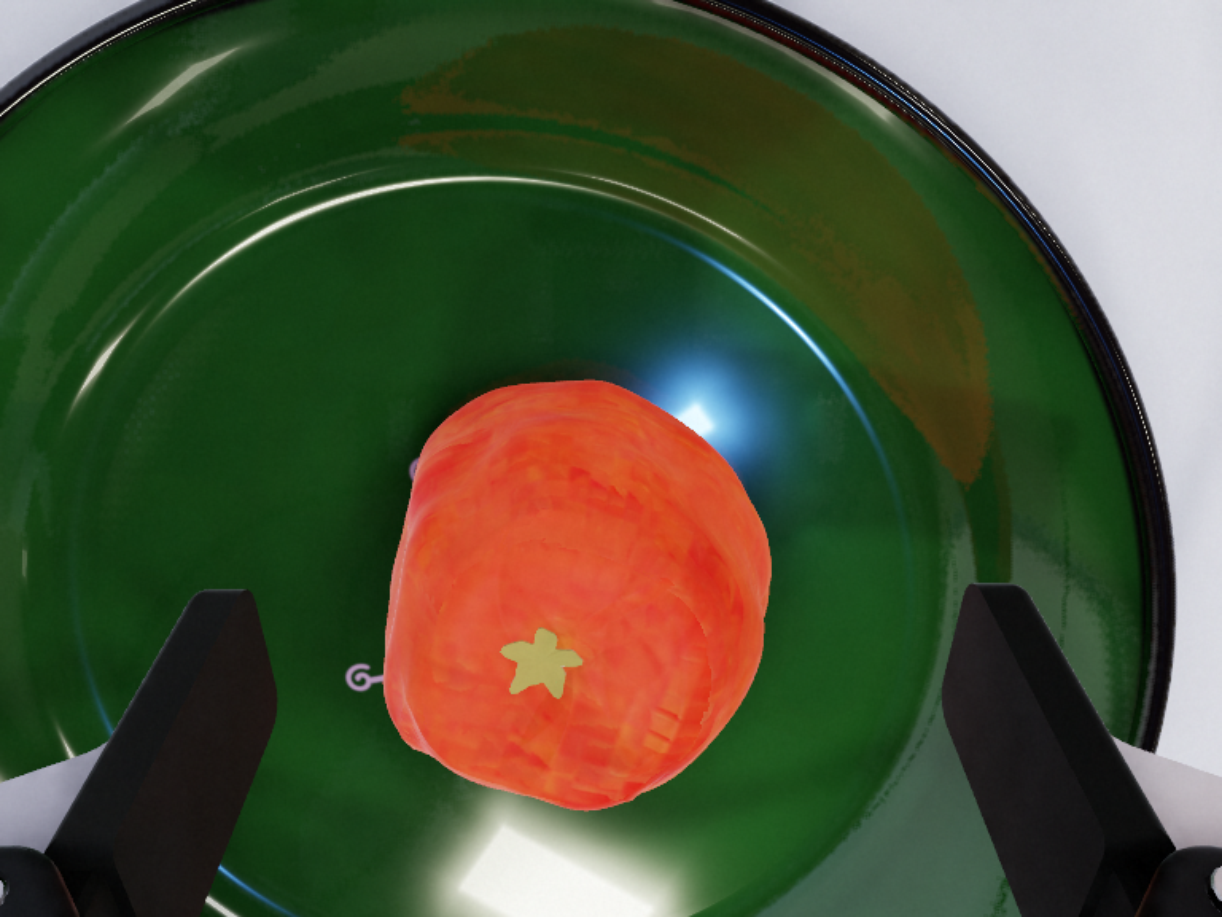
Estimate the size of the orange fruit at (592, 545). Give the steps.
Real size ~ 6.5 cm
Edges: (534, 797), (628, 390)
Size in the image = sqrt((628 - 534)**2 + (797 - 390)**2) = 418 px
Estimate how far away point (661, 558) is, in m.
0.129
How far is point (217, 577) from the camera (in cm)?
18.3
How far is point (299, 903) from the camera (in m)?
0.202
